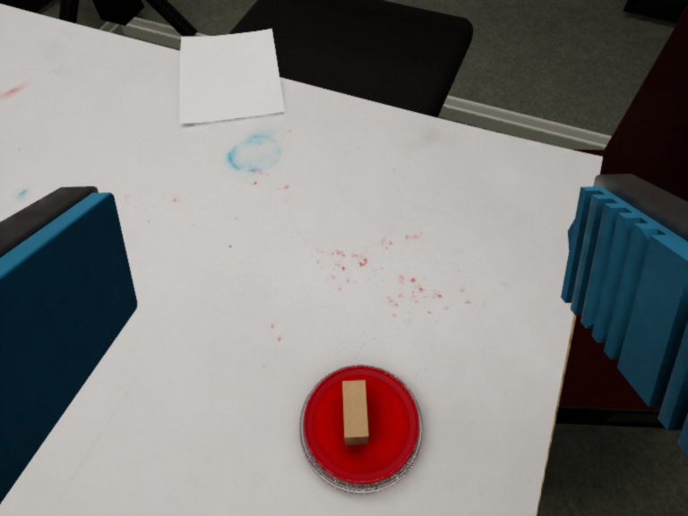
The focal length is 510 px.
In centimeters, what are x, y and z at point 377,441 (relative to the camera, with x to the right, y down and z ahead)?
(2.1, 11.6, 32.6)

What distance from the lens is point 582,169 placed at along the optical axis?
0.46m

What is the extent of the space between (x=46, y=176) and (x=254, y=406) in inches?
11.85

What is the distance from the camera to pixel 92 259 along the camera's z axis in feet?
0.24

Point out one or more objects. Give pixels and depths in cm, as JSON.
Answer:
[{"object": "wooden block stamp", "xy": [353, 429], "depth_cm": 30.8}]

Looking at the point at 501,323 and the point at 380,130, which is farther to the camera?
the point at 380,130

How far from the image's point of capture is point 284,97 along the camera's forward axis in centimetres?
52.3

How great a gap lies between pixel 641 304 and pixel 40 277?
7.5 centimetres

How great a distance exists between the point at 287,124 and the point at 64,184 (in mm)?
211

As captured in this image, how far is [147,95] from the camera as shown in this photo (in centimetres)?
52.8

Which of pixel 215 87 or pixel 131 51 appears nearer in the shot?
pixel 215 87

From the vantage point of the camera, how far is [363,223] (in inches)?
17.17

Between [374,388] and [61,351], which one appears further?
[374,388]

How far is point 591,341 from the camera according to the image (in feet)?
2.61

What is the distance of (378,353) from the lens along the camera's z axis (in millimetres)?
373

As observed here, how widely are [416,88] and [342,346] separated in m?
0.54

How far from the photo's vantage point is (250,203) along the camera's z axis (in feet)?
1.48

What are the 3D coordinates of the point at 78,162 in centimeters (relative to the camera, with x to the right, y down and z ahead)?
(-24.9, -8.9, 48.0)
